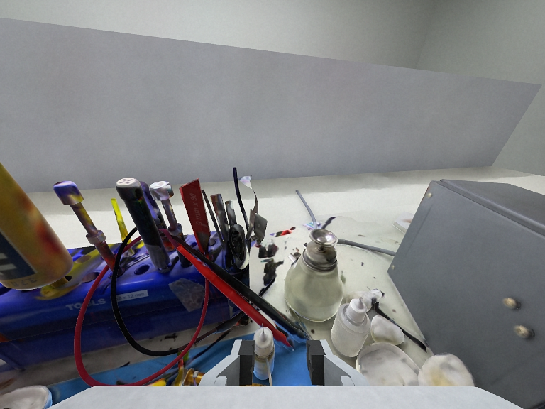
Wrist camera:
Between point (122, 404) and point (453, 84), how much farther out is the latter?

678 millimeters

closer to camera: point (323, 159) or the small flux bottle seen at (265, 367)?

The small flux bottle seen at (265, 367)

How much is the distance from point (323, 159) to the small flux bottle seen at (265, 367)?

730 millimeters

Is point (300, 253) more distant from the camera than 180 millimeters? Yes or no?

Yes

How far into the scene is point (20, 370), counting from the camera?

177 millimeters

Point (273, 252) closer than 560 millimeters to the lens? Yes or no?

Yes

